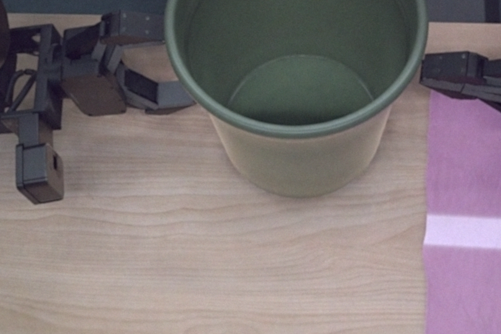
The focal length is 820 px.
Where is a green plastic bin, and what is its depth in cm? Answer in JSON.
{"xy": [357, 29], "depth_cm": 80.6}
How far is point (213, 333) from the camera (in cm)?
78.0
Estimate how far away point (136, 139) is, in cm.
86.3
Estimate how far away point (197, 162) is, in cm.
84.9
